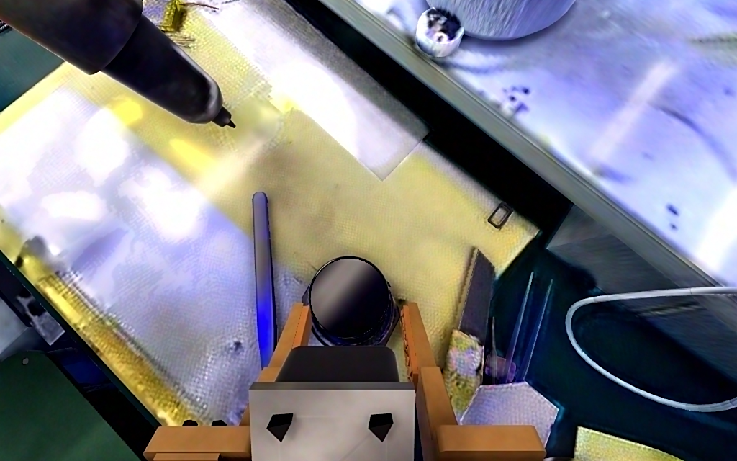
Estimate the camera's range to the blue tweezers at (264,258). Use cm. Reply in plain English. 17.7 cm from the camera.
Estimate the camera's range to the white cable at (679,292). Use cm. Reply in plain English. 11.5 cm from the camera.
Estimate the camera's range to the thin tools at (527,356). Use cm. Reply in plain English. 17.1 cm from the camera.
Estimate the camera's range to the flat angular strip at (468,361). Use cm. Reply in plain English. 16.5 cm from the camera.
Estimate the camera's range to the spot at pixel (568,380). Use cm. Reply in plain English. 17.2 cm from the camera.
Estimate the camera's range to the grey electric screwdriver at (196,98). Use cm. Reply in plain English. 13.9 cm from the camera.
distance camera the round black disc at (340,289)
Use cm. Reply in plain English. 16.2 cm.
